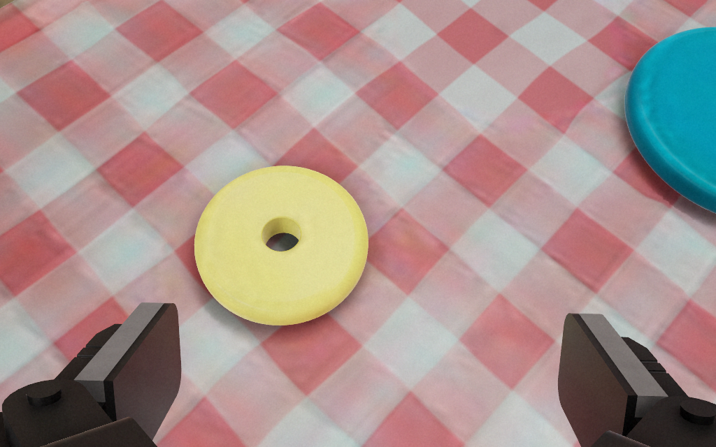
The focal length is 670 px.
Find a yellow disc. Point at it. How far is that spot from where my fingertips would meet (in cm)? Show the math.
Where the fingertips would meet: at (369, 336), depth ≈ 15.5 cm
Yellow disc: at (232, 260), depth ≈ 28.3 cm
Forward = object depth - fingertip depth = 28.3 - 15.5 = 12.8 cm
Right of the fingertips ≈ -5.5 cm
Down from the fingertips ≈ -1.1 cm
Straight-line distance = √(forward² + right² + down²) = √(12.8² + (-5.5)² + (-1.1)²) = 14.0 cm
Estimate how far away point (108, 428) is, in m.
0.088
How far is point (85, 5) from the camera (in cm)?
36.7
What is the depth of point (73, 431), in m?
0.096
